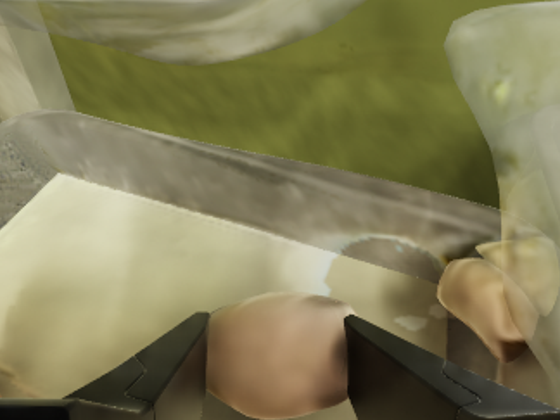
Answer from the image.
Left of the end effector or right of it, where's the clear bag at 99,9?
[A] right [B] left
B
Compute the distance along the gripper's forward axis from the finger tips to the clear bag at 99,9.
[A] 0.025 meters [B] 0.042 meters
B
